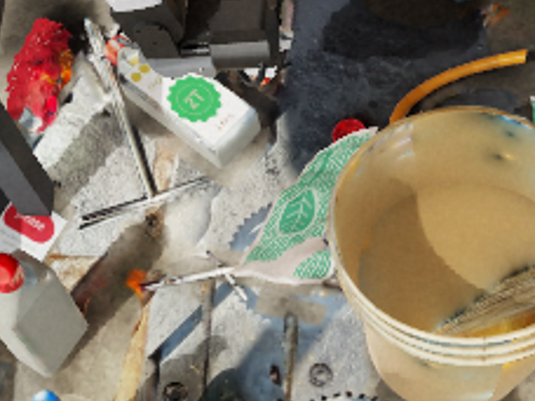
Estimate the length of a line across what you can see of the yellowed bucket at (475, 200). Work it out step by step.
True size ≈ 28.8 cm
Opposite edges: (415, 113), (529, 374)
Size in pixels = √((529 − 415)² + (374 − 113)²) = 285 px
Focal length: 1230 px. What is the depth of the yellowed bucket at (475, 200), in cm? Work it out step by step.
Depth = focal length × true size / size in pixels = 1230 × 28.8 / 285 = 124.3 cm
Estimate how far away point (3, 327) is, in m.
1.361
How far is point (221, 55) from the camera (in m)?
1.183
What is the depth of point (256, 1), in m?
1.160
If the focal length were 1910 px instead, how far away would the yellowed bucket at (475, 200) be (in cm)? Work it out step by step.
Depth = focal length × true size / size in pixels = 1910 × 28.8 / 285 = 193.0 cm
